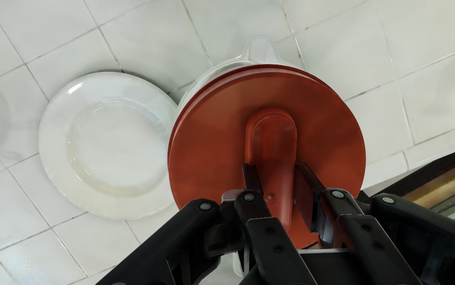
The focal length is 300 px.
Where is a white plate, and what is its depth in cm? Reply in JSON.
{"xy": [125, 168], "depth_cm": 43.5}
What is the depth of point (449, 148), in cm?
44.2
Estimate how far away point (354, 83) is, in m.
0.412
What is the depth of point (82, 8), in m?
0.378
